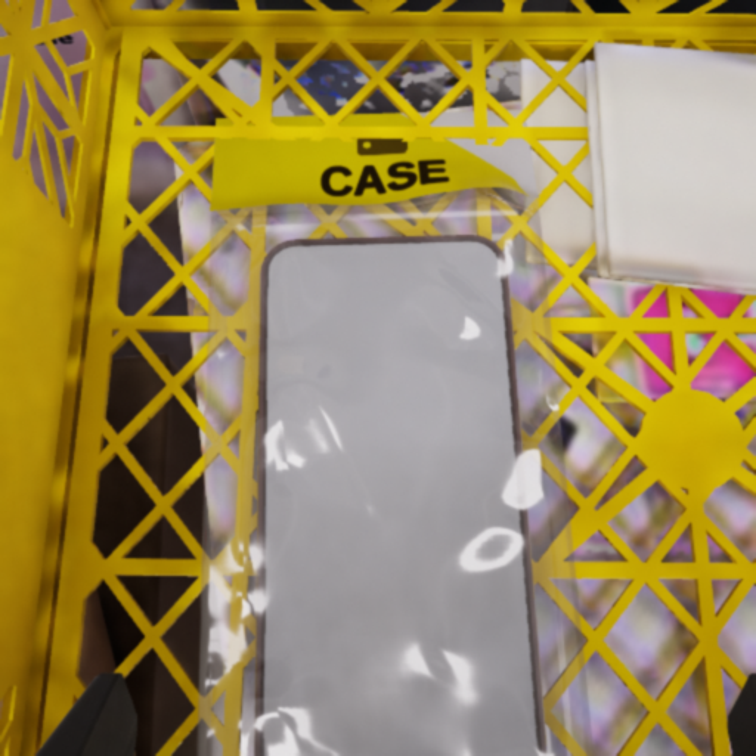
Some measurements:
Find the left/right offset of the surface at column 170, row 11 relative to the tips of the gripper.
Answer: left by 7.7 cm
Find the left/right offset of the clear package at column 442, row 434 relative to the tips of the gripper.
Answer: right by 1.0 cm
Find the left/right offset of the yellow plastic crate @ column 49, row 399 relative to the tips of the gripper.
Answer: left by 10.2 cm
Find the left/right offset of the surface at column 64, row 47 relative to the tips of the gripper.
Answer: left by 17.6 cm
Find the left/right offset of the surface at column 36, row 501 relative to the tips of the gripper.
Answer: left by 10.2 cm
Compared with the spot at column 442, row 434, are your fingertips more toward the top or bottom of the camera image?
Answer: bottom
